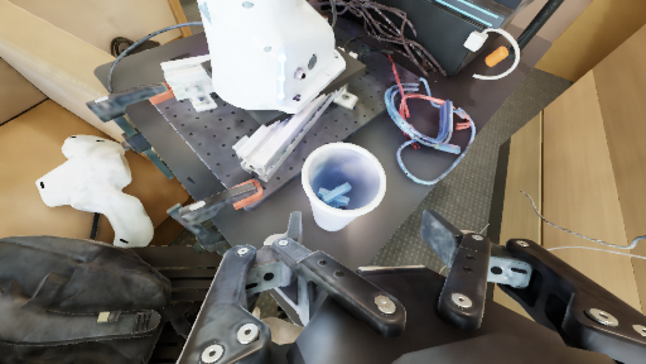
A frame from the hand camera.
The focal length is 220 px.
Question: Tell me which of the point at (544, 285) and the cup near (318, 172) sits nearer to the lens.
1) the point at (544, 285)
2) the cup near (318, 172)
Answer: 1) the point at (544, 285)

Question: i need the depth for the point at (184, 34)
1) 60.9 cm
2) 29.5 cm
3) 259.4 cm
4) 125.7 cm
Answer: 4) 125.7 cm

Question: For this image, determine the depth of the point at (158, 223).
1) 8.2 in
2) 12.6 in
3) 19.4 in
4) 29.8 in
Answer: 4) 29.8 in

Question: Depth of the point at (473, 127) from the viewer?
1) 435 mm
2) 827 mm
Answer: 1) 435 mm

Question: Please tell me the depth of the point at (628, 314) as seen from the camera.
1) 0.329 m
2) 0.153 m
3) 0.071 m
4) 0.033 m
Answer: 3) 0.071 m

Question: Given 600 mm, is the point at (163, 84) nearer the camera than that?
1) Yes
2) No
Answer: 1) Yes

